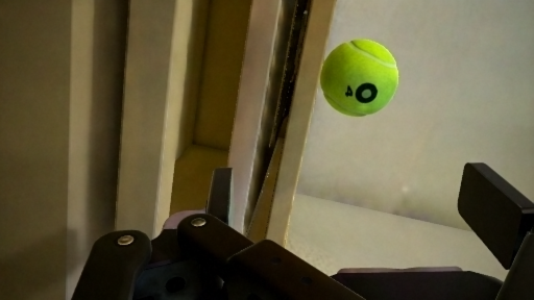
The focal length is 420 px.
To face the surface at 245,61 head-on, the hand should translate 4 centimeters to the left and 1 centimeter up.
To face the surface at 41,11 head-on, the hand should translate 12 centimeters to the left and 6 centimeters up.
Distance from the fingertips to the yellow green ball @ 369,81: 18 centimeters.
